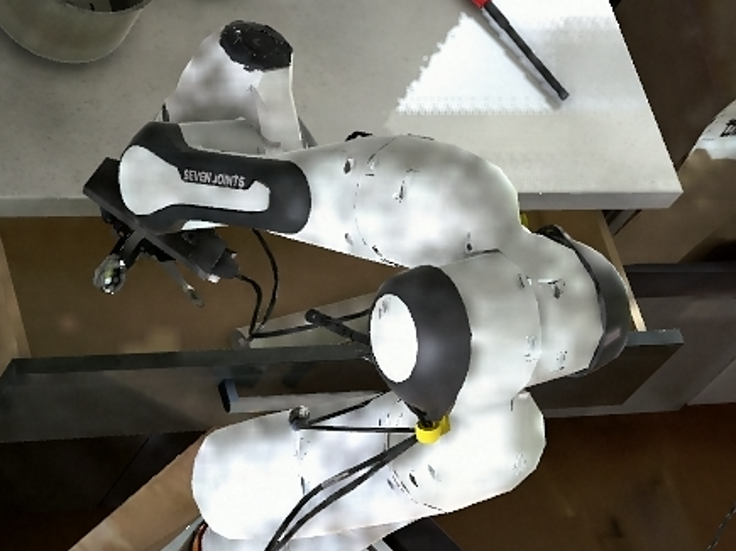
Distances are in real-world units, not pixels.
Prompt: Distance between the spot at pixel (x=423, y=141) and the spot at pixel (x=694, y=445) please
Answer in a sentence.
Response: Between the spot at pixel (x=423, y=141) and the spot at pixel (x=694, y=445), the distance is 2.03 m.

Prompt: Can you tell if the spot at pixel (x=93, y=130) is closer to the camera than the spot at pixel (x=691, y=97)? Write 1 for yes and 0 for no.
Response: 1

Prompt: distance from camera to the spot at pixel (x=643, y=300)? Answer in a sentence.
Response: The spot at pixel (x=643, y=300) appears at a camera distance of 3.71 m.

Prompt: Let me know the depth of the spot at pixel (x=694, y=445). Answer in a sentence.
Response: In this image, the depth of the spot at pixel (x=694, y=445) is roughly 4.09 m.

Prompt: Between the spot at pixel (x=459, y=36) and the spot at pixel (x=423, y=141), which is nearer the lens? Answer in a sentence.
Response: Measured from the camera, the closer of the spot at pixel (x=423, y=141) and the spot at pixel (x=459, y=36) is the spot at pixel (x=423, y=141).

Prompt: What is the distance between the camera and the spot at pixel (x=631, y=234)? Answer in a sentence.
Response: The depth at the spot at pixel (x=631, y=234) is 3.44 m.

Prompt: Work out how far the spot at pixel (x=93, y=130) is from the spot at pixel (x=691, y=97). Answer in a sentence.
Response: The vector from the spot at pixel (x=93, y=130) to the spot at pixel (x=691, y=97) has a length of 0.90 m.

